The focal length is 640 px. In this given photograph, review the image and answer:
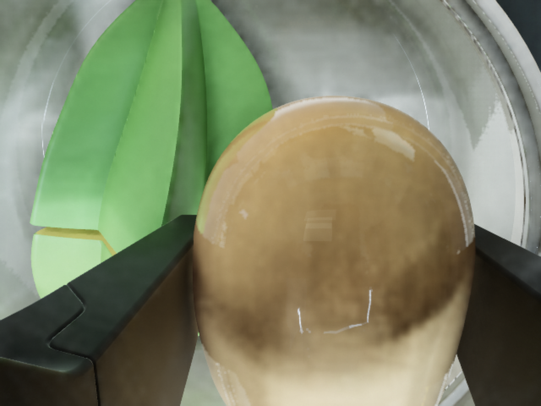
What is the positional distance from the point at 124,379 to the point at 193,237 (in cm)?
3.0

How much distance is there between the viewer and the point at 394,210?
3.04 inches

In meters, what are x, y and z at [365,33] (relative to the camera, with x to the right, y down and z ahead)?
(0.021, -0.037, 0.140)

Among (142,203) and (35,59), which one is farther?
(35,59)

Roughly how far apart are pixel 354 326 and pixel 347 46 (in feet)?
0.27

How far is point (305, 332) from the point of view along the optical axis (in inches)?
3.10

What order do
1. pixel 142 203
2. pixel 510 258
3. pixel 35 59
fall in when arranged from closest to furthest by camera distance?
1. pixel 510 258
2. pixel 142 203
3. pixel 35 59

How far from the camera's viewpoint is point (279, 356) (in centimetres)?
8.1

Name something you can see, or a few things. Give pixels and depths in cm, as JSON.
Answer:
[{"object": "oval toy food", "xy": [327, 266], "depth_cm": 7.6}]

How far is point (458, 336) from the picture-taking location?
0.09m

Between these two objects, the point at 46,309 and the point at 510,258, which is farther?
the point at 510,258

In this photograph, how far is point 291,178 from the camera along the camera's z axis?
0.08m

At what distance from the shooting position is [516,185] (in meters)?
0.11

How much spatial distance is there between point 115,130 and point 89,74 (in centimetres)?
1.1

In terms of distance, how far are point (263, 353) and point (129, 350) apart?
0.066ft

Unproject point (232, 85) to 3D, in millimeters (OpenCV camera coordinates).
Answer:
(-7, -22, 120)

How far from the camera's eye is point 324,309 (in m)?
0.08

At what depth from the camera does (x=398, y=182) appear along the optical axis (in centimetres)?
7.8
